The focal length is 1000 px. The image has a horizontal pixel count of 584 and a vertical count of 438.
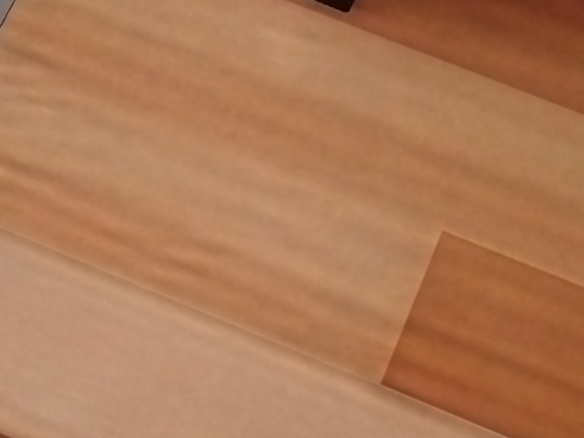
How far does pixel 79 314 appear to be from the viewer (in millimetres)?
169

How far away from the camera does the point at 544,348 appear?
0.168 meters

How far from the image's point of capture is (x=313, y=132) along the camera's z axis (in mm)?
179

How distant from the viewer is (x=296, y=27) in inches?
7.28

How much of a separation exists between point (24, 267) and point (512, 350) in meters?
0.085

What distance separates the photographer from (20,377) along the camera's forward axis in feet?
0.543

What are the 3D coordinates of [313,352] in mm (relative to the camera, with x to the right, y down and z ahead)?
(4, 23, 168)

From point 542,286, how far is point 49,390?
0.281 feet

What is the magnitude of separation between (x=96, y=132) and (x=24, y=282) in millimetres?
30

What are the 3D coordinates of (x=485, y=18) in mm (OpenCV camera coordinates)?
(35, -36, 186)

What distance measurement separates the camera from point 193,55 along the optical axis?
0.183 m

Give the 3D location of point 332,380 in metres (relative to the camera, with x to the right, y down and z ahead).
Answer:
(0.007, 0.027, 0.166)

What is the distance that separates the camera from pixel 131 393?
165 millimetres

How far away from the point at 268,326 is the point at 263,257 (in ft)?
0.040

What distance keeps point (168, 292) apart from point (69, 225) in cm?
2.1

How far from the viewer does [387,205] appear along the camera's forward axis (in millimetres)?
175

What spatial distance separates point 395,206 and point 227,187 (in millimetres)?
30

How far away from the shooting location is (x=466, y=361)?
168 mm
